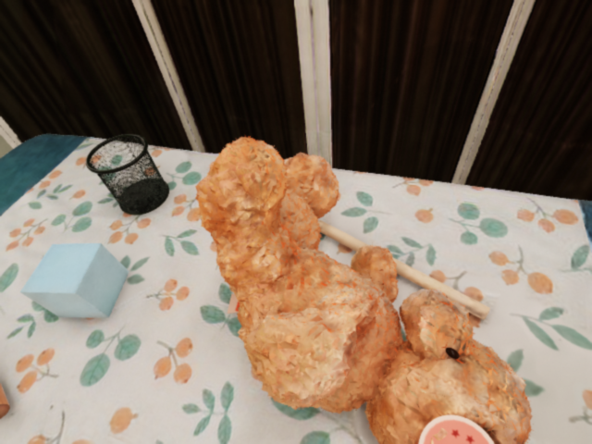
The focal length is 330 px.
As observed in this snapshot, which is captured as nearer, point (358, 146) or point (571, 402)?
point (571, 402)

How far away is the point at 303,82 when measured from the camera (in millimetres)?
726

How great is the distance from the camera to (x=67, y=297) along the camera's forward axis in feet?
1.256

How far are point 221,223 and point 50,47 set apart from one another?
2.950 ft

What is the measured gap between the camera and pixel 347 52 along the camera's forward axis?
0.690 m

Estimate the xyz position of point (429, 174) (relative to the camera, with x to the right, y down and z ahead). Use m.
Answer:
(0.454, -0.162, 1.125)

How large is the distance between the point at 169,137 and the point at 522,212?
998 mm

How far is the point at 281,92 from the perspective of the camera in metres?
0.789

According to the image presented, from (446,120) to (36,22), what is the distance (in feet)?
3.589

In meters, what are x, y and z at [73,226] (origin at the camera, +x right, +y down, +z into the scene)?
(-0.362, 0.007, 0.540)

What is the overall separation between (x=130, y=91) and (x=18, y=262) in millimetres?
636

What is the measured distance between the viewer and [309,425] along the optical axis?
32.8cm

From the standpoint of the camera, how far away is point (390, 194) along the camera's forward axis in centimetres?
51.4

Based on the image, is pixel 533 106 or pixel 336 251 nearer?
pixel 336 251

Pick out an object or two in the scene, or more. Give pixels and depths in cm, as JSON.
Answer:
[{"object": "orange-brown plush toy", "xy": [289, 320], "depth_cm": 24.7}, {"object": "blue cube", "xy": [67, 266], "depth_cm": 39.8}, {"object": "black mesh pen cup", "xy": [137, 200], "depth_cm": 52.0}]

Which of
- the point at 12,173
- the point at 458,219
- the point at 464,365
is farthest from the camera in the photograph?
the point at 12,173

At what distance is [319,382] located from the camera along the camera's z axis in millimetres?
230

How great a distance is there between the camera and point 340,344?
0.235 m
